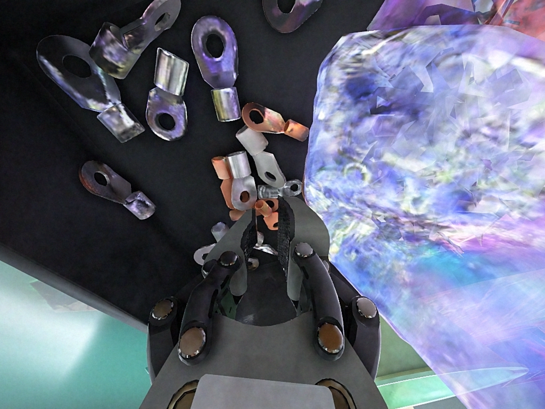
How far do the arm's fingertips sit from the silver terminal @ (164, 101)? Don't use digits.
Nine centimetres.

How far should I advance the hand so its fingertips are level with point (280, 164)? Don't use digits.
Two centimetres.

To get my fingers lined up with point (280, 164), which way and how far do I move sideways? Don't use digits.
One centimetre to the right.

